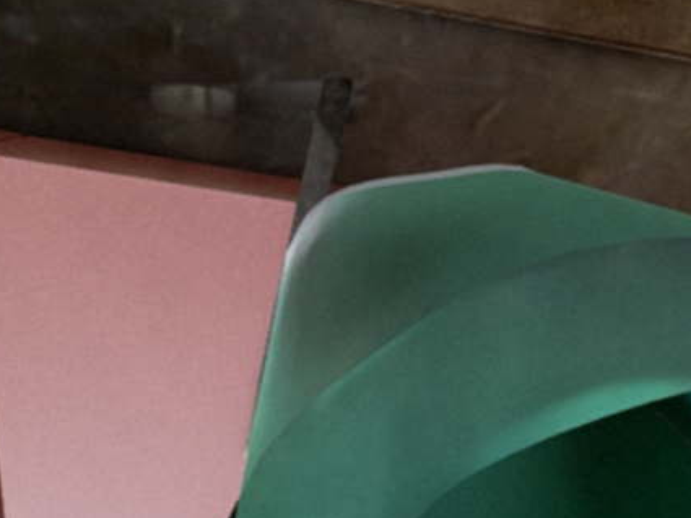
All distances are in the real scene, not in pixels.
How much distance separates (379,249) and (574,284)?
0.232 feet

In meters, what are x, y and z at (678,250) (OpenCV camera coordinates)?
(0.078, -0.002, 0.107)

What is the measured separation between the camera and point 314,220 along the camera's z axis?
23.3 cm

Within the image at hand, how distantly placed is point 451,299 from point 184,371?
1.040 ft

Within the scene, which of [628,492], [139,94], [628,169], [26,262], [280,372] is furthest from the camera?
[628,169]

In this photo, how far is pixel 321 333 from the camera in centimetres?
14.2

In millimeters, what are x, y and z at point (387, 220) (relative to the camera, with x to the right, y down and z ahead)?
(17, -16, 188)

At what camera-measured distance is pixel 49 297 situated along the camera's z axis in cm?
34.4

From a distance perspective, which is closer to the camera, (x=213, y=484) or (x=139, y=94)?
(x=139, y=94)

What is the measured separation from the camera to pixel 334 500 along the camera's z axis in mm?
123

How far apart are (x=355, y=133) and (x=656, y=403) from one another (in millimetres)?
276

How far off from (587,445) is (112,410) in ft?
1.158

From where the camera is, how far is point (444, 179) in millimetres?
233

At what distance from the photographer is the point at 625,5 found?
0.338 meters

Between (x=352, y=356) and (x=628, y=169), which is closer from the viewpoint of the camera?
(x=352, y=356)

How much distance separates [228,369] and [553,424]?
11.84 inches

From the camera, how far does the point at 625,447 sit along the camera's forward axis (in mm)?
252

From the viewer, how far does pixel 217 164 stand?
0.389 meters

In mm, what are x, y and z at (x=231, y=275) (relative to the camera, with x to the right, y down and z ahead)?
(-85, 12, 341)

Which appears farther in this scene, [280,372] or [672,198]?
[672,198]

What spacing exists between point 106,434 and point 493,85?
1.438 feet

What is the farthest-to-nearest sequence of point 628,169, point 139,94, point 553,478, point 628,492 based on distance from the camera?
1. point 628,169
2. point 139,94
3. point 553,478
4. point 628,492

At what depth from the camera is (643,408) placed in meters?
0.267
